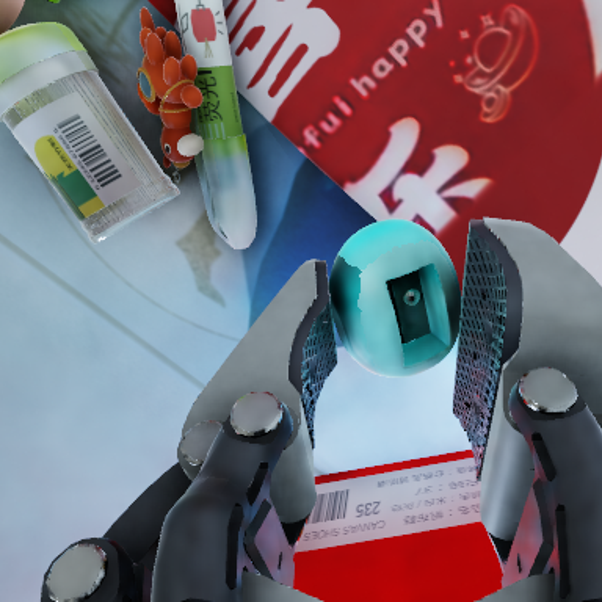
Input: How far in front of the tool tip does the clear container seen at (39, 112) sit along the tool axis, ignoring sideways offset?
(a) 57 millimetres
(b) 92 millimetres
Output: (b)
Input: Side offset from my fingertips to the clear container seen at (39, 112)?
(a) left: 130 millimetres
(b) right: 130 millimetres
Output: (a)
